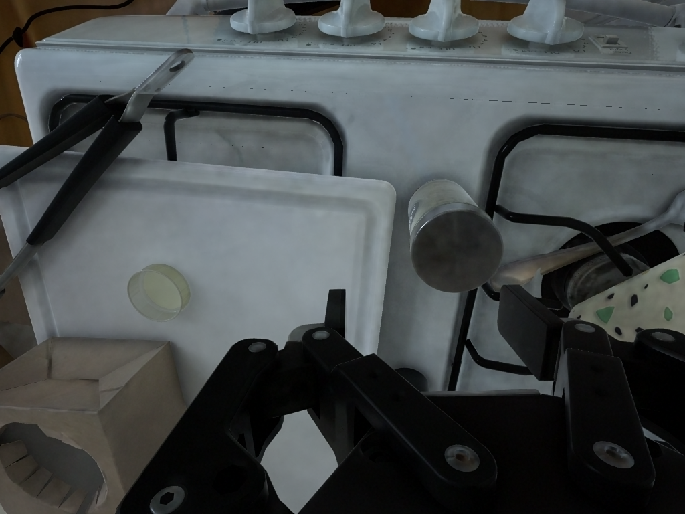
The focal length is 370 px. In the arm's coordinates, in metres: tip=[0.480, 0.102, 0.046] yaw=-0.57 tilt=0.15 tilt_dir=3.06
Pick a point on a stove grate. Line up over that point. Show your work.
Stove grate: pixel (180, 108)
Spot straight below the gripper: (410, 223)
Gap right in the picture ≈ -0.167 m
Gap up in the picture ≈ 0.084 m
Picture right, in the arm's axes = (cos(yaw), sin(yaw)) = (cos(-0.57), sin(-0.57)) = (0.842, -0.540)
Picture up, in the arm's axes = (-sin(yaw), cos(yaw)) = (0.540, 0.842)
Move = gap right × picture right + gap up × picture up = -0.167 × (0.842, -0.540) + 0.084 × (0.540, 0.842) = (-0.095, 0.161) m
Goal = tip + move = (0.480, 0.102) + (-0.095, 0.161) = (0.385, 0.263) m
Length of the move = √((-0.095)² + 0.161²) = 0.187 m
Lined up already (within 0.02 m)? 0.187 ≥ 0.02, so no
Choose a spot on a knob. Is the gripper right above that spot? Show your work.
Knob: pixel (547, 22)
Spot straight below the gripper: (410, 223)
Gap right in the picture ≈ 0.087 m
Gap up in the picture ≈ 0.131 m
Picture right, in the arm's axes = (cos(yaw), sin(yaw)) = (cos(-0.57), sin(-0.57)) = (0.842, -0.540)
Picture up, in the arm's axes = (-sin(yaw), cos(yaw)) = (0.540, 0.842)
Move = gap right × picture right + gap up × picture up = 0.087 × (0.842, -0.540) + 0.131 × (0.540, 0.842) = (0.144, 0.063) m
Goal = tip + move = (0.480, 0.102) + (0.144, 0.063) = (0.624, 0.165) m
Length of the move = √(0.144² + 0.063²) = 0.157 m
Lined up (within 0.02 m)? 0.157 ≥ 0.02, so no
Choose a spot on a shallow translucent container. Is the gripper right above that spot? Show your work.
Shallow translucent container: pixel (166, 286)
Spot straight below the gripper: (410, 223)
Gap right in the picture ≈ -0.179 m
Gap up in the picture ≈ -0.039 m
Picture right, in the arm's axes = (cos(yaw), sin(yaw)) = (cos(-0.57), sin(-0.57)) = (0.842, -0.540)
Picture up, in the arm's axes = (-sin(yaw), cos(yaw)) = (0.540, 0.842)
Move = gap right × picture right + gap up × picture up = -0.179 × (0.842, -0.540) + (-0.039) × (0.540, 0.842) = (-0.172, 0.064) m
Goal = tip + move = (0.480, 0.102) + (-0.172, 0.064) = (0.308, 0.166) m
Length of the move = √((-0.172)² + 0.064²) = 0.184 m
Lined up (within 0.02 m)? 0.184 ≥ 0.02, so no
